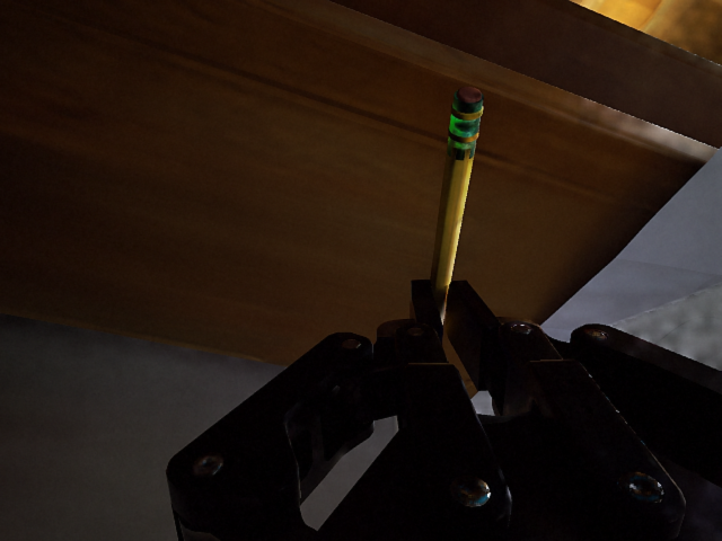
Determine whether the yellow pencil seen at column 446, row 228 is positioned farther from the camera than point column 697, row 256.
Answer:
Nope.
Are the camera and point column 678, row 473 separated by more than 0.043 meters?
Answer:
Yep.
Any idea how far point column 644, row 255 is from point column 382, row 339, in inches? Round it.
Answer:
6 inches.
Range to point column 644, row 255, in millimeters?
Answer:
215 millimeters.
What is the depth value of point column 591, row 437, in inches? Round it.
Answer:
3 inches.
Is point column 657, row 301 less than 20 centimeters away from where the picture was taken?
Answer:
Nope.
